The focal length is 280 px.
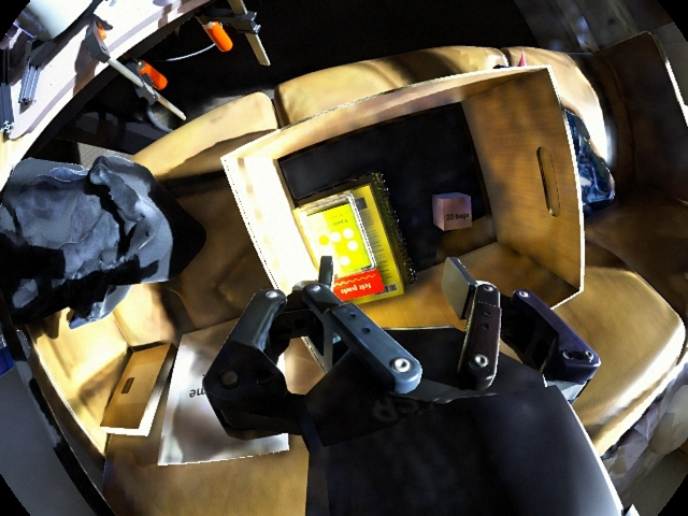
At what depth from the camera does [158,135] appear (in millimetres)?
563

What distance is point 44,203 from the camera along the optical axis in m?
0.238

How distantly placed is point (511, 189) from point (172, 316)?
0.725m

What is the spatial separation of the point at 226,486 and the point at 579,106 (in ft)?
3.606

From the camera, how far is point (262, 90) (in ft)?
2.879

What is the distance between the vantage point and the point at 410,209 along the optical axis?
48.9 centimetres

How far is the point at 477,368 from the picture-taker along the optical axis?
0.234 feet

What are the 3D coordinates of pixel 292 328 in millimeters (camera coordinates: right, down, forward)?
(-22, 30, 117)

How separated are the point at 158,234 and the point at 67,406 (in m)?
0.446

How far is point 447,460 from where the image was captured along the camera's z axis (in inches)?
1.28

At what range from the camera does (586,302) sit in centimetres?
34.0

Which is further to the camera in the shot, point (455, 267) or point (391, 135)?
point (391, 135)

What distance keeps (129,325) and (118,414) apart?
22.7cm

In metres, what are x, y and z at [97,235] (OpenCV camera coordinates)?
(-0.352, -0.031, 0.289)

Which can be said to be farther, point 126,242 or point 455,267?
point 126,242

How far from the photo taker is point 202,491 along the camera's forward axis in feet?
0.870

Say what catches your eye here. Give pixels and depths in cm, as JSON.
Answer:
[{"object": "dark crumpled garment", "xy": [63, 259], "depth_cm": 24.8}, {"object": "spiral notebook", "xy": [382, 198], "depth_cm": 46.2}, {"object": "brown package", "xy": [141, 387], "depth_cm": 43.4}, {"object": "yellow book", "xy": [395, 278], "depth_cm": 48.3}, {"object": "small pink box", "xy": [454, 214], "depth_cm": 44.0}]
